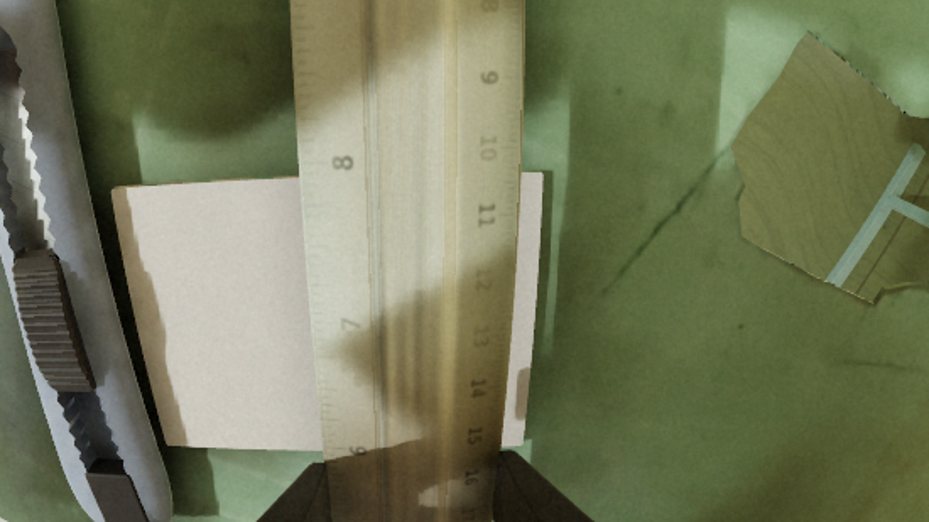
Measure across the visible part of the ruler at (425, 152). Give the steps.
Physical span: about 3.1 cm
Edge pixels: (299, 156), (521, 150)
Span in the image = sqrt((521 - 299)^2 + (156 - 150)^2) = 222 px
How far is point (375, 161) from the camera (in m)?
0.08
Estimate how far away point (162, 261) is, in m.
0.12
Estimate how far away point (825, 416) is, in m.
0.14
